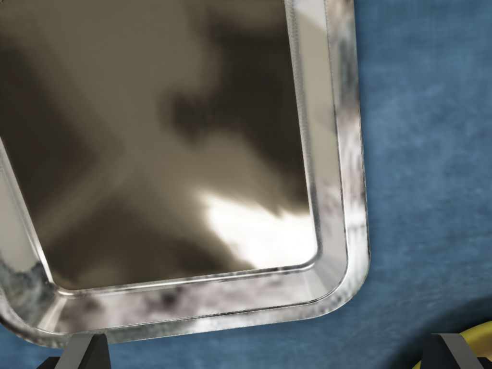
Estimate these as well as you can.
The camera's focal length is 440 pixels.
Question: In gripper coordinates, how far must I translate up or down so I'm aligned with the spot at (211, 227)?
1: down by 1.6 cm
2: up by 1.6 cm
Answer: 1

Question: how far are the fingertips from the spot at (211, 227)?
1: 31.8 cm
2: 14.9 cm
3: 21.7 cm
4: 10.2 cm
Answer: 4

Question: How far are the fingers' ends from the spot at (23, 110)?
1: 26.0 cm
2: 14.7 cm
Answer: 2

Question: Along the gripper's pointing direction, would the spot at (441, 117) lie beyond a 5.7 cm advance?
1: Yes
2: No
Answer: 1

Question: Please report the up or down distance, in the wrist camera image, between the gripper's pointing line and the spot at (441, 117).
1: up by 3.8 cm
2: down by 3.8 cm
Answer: 1

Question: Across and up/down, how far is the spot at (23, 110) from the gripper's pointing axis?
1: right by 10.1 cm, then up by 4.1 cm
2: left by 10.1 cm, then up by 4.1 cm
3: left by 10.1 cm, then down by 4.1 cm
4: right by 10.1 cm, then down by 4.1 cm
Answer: 2

